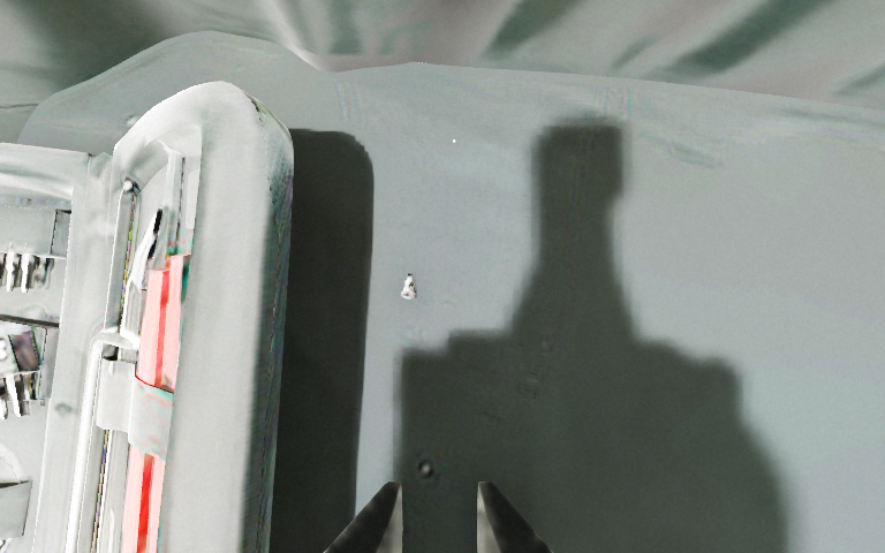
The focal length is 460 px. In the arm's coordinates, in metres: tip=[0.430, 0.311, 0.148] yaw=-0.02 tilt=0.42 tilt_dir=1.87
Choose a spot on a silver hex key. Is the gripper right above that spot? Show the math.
Silver hex key: at (89, 384)
Spot straight below the gripper: (465, 447)
Offset right in the image ≈ -0.125 m
Offset up in the image ≈ 0.020 m
Image right, in the arm's axes = (cos(yaw), sin(yaw)) = (cos(-0.02), sin(-0.02)) = (1.000, -0.020)
Image up, in the arm's axes = (-sin(yaw), cos(yaw)) = (0.020, 1.000)
Move = offset right × image right + offset up × image up = -0.125 × (1.000, -0.020) + 0.020 × (0.020, 1.000) = (-0.125, 0.022) m
Target = tip + move = (0.430, 0.311) + (-0.125, 0.022) = (0.305, 0.333) m
Distance to move = √((-0.125)² + 0.022²) = 0.127 m
Lined up (within 0.02 m)? 0.127 ≥ 0.02, so no
